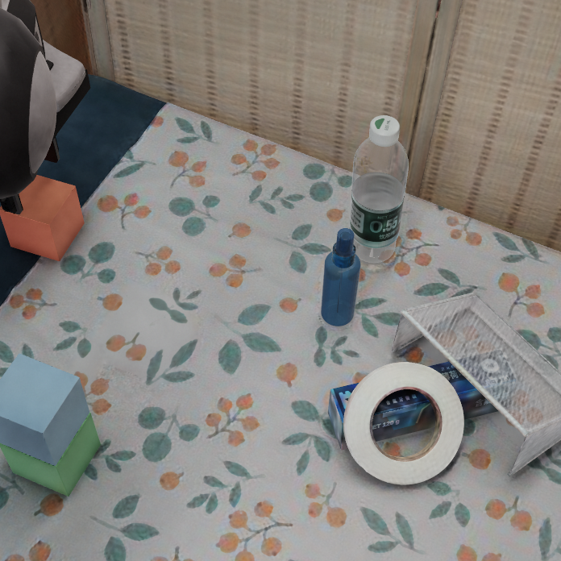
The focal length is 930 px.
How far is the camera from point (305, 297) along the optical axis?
1167 mm

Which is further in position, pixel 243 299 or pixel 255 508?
pixel 243 299

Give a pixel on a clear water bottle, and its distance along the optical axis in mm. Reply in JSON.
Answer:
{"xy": [371, 176], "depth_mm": 1065}

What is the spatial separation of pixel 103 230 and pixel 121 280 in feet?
0.285

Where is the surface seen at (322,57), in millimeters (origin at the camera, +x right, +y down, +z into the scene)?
(58, -311, 1321)

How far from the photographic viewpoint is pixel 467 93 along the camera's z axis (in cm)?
128.8

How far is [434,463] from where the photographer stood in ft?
3.289

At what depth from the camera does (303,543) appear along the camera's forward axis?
96.7cm

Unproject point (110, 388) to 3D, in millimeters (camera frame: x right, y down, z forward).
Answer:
(-197, 126, 1081)

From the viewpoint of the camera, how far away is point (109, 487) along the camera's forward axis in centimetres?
100.4

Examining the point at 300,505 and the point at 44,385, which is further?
the point at 300,505

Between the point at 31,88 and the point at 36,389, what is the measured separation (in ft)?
1.582

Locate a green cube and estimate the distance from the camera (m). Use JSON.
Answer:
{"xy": [71, 471], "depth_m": 0.980}

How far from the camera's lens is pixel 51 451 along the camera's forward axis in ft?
3.015

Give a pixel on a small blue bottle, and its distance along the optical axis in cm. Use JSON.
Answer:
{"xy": [333, 294], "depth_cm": 109.5}

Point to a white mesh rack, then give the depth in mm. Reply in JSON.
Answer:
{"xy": [540, 418], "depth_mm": 978}

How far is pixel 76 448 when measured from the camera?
973 millimetres

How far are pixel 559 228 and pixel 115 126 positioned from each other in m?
0.680

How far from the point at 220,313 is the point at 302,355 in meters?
0.118

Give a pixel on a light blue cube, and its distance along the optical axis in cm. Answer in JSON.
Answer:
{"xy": [30, 387], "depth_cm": 91.8}

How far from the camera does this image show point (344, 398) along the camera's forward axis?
1.018 metres

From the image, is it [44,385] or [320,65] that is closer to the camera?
[44,385]
